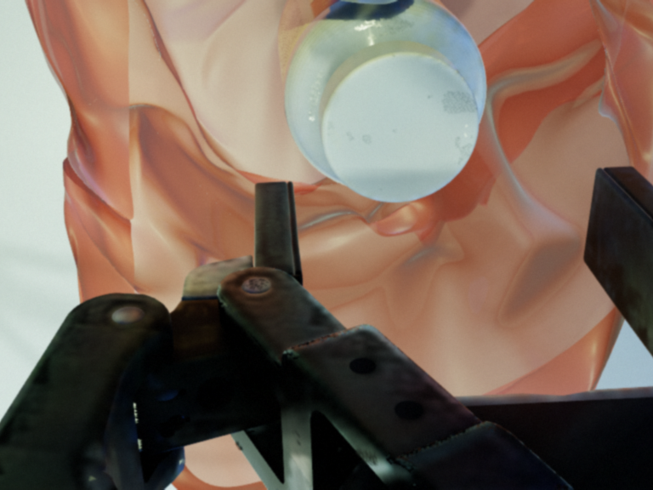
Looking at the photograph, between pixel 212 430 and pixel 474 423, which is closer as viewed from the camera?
pixel 474 423

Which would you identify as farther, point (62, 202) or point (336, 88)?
point (62, 202)

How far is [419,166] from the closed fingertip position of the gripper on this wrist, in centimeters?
4.3

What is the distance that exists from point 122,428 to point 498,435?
47mm

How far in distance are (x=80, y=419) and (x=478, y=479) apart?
45mm

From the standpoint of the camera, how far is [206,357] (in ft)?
0.382

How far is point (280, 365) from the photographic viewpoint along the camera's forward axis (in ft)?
0.346

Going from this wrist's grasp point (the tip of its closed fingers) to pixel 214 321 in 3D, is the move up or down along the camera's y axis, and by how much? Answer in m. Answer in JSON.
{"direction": "down", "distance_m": 0.018}

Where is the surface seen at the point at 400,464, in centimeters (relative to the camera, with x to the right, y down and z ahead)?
(0.7, 2.1, 8.2)

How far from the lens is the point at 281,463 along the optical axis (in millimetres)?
119

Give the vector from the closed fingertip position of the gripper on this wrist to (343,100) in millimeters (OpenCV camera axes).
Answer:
(-19, -28, 32)

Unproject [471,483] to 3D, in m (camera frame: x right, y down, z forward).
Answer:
(0.013, 0.022, 0.078)

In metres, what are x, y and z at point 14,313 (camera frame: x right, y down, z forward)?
(-0.126, 0.028, 0.339)

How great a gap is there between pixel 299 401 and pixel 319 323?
0.014 m

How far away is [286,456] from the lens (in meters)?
0.111

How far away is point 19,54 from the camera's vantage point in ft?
0.956

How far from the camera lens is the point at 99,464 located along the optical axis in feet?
0.292

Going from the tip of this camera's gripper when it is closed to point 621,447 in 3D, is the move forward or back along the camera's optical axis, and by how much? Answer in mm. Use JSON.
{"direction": "back", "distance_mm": 80}

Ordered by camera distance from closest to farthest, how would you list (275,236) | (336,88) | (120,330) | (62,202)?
(120,330)
(275,236)
(336,88)
(62,202)

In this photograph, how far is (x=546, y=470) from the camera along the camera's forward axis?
3.14 inches

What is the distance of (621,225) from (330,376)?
0.270 feet

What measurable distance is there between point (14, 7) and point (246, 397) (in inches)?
8.39

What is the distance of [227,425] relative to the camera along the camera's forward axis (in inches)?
4.84

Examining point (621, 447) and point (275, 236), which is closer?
point (621, 447)

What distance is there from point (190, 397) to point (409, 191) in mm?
113

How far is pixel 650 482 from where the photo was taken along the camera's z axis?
0.294ft

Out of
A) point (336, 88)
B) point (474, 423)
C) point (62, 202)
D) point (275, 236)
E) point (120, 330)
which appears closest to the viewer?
point (474, 423)
